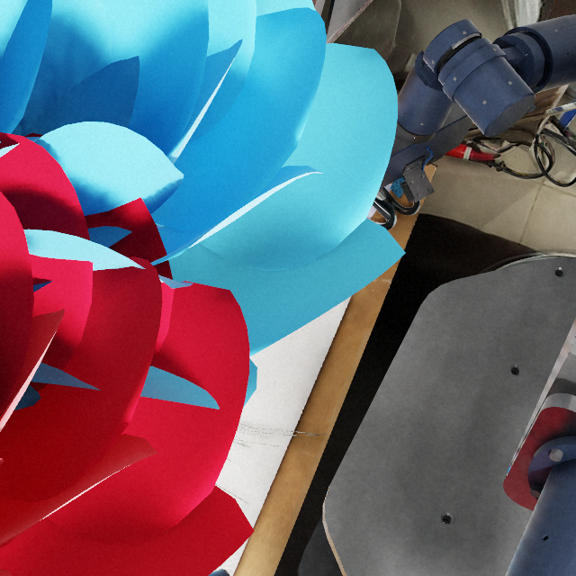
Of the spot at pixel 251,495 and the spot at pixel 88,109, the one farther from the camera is the spot at pixel 251,495.
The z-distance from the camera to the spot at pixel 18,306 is 1.26 m.
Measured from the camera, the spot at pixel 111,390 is 1.27 m away.
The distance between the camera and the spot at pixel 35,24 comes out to 1.36 m.
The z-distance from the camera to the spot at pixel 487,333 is 2.28 m.
